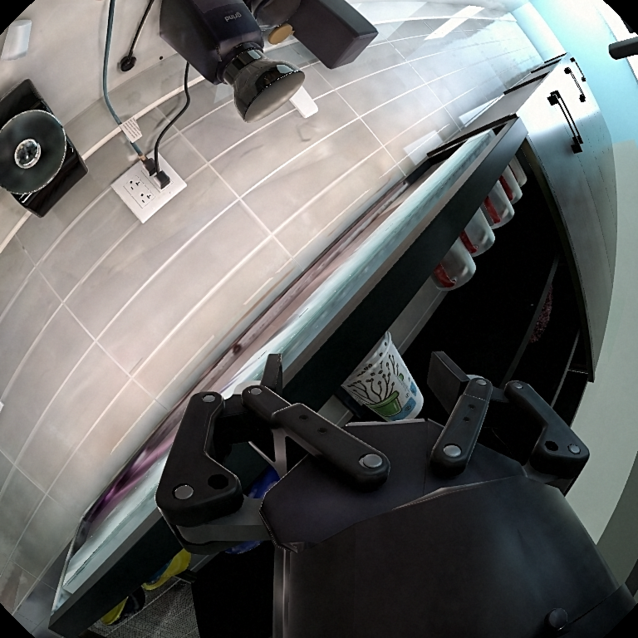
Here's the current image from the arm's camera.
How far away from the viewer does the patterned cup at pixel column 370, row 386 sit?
about 0.314 m
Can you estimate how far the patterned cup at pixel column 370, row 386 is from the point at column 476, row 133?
about 0.702 m
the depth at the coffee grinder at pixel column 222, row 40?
about 0.312 m
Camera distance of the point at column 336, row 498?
about 0.067 m
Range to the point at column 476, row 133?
about 0.576 m
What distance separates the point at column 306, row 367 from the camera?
about 0.266 m
